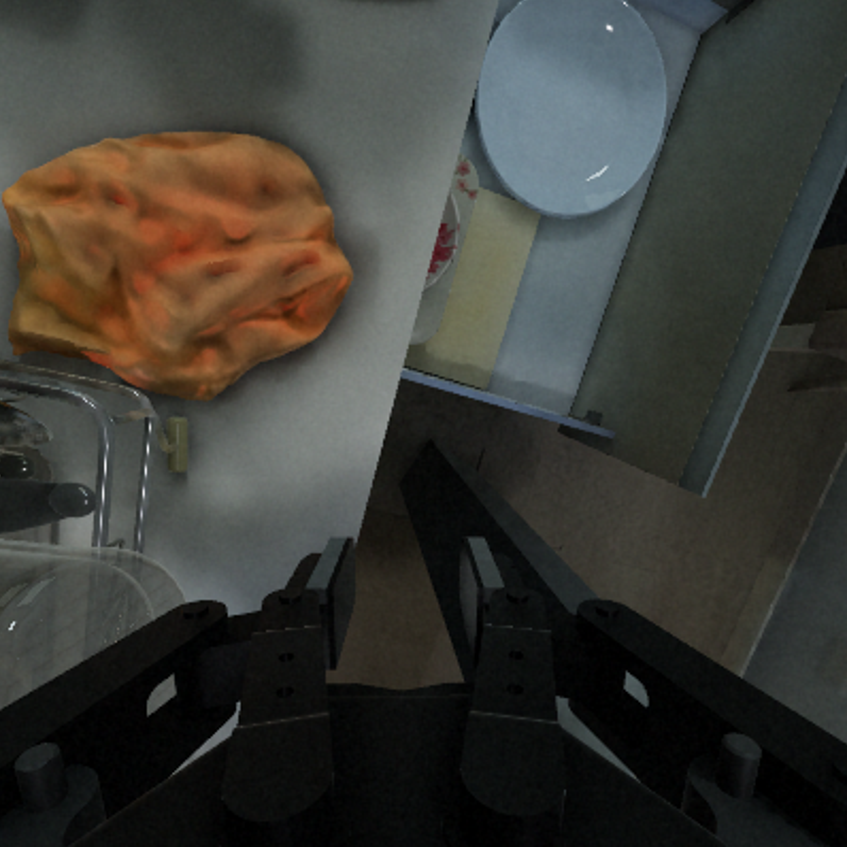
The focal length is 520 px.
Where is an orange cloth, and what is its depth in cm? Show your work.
Pixel: (241, 269)
Endpoints: (19, 274), (346, 259)
Size in pixels = √((346 - 19)² + (274 - 259)²) = 327 px
Physical size ≈ 19.7 cm
Distance from the camera = focal length · physical size / size in pixels = 520 · 19.7 / 327 = 31.3 cm
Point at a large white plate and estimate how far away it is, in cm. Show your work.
Pixel: (543, 137)
Endpoints: (477, 98), (665, 98)
Size in pixels = 665 - 477 = 188 px
Physical size ≈ 25.8 cm
Distance from the camera = focal length · physical size / size in pixels = 520 · 25.8 / 188 = 71.4 cm
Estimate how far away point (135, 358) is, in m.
0.333
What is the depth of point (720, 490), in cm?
147.1
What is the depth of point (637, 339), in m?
0.685
